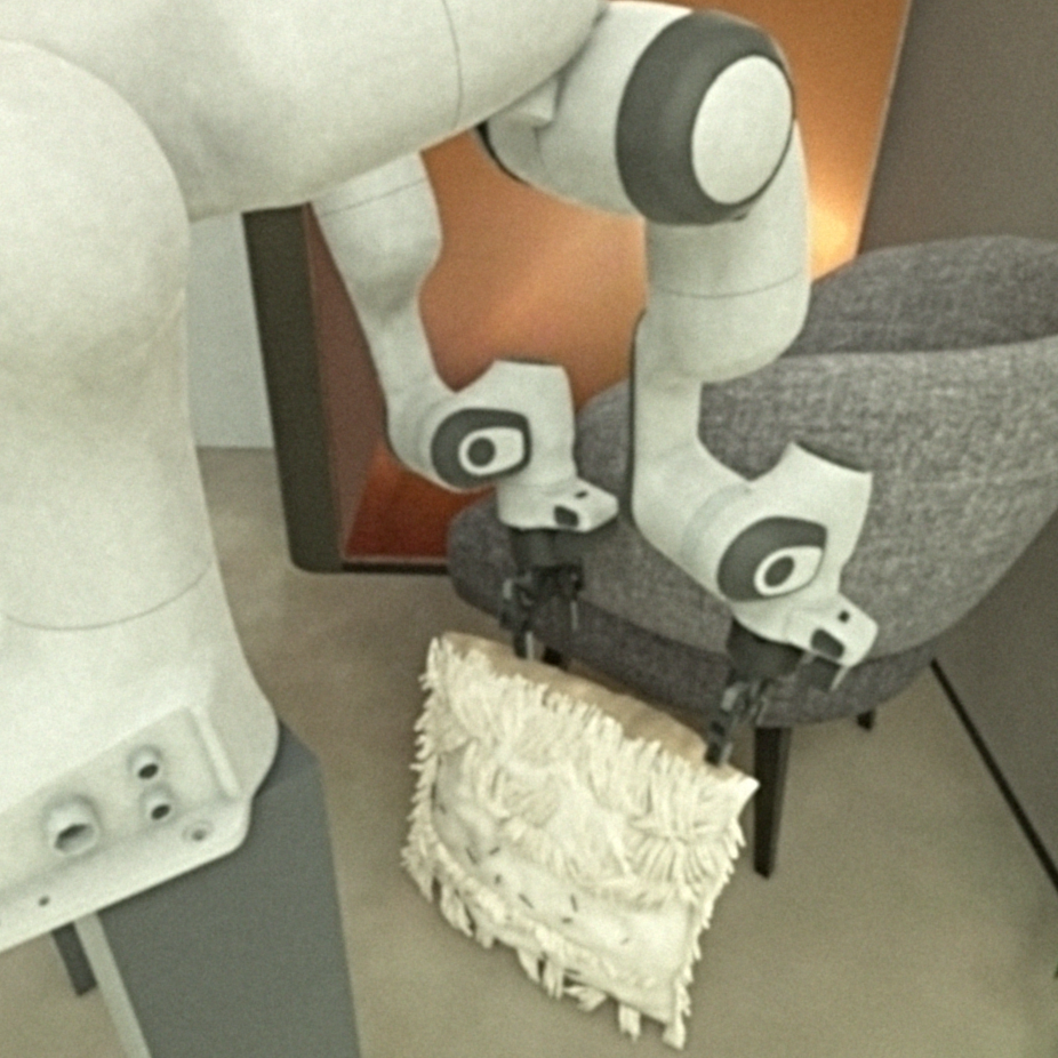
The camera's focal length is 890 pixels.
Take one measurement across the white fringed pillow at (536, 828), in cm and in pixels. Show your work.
True size ~ 41.4 cm
Endpoints: (420, 780), (711, 901)
Size in pixels = sqrt((711 - 420)**2 + (901 - 780)**2) = 315 px
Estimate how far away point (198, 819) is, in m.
0.49
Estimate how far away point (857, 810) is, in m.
1.44
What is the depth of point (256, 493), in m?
2.29
